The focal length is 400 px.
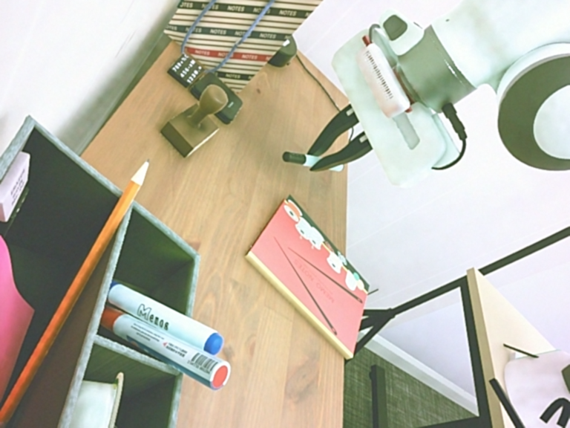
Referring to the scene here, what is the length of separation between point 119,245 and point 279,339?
241 millimetres

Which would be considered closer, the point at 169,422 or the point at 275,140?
the point at 169,422

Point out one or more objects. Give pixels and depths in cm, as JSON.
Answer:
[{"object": "orange pencil", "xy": [29, 372], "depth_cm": 23.8}, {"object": "blue ended marker", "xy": [151, 310], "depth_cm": 27.1}, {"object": "wooden stamp", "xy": [181, 131], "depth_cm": 44.8}, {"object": "red notebook", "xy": [318, 299], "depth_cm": 49.0}]

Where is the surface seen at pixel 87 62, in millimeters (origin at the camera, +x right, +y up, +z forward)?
(-154, 118, 313)

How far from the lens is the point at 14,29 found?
0.480 ft

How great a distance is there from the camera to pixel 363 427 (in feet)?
4.987

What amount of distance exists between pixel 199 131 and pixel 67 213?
0.751 ft

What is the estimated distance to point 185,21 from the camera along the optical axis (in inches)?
21.20

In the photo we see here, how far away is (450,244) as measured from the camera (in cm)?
127.1

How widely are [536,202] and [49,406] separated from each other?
1.228 m

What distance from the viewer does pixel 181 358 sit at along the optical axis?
0.242 m

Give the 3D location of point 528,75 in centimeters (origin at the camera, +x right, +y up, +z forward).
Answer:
(20.6, 11.7, 34.0)

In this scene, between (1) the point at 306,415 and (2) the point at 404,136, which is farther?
(2) the point at 404,136

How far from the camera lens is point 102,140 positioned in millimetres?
396

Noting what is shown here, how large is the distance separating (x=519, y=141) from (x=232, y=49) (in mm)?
373

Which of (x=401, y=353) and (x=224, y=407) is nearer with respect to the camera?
(x=224, y=407)

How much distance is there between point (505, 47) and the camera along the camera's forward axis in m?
0.391

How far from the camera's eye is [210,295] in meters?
0.396
